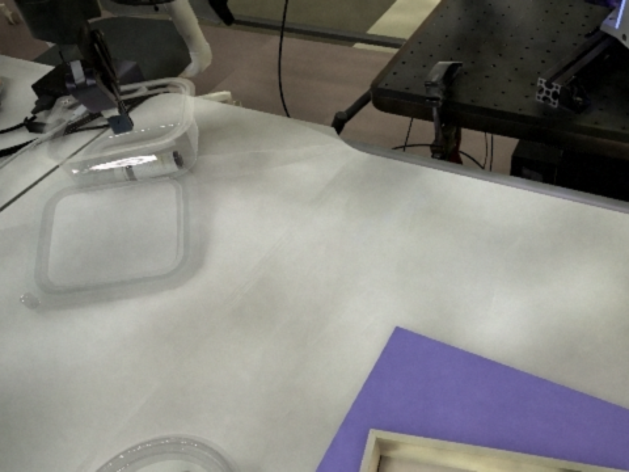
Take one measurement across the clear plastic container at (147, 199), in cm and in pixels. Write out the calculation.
Physical size ≈ 16.8 cm
Opposite edges: (41, 193), (197, 193)
Apparent size = 197 - 41 = 156 px
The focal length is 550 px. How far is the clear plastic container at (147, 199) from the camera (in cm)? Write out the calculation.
Distance = focal length × physical size / apparent size = 550 × 16.8 / 156 = 59.2 cm
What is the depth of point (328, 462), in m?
0.424
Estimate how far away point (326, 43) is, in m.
2.422
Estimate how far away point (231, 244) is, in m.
0.597
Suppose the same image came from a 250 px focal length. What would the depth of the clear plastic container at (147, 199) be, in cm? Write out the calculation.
Distance = focal length × physical size / apparent size = 250 × 16.8 / 156 = 26.9 cm
